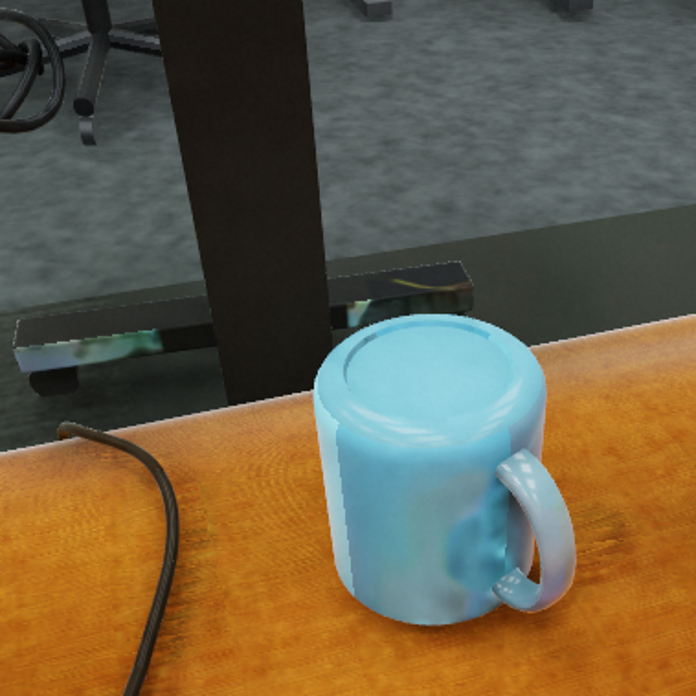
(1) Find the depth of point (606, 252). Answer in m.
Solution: 1.494 m
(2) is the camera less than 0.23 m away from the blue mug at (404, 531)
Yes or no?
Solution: no
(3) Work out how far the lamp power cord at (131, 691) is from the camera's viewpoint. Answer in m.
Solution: 0.306 m
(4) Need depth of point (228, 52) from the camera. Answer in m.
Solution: 0.543 m
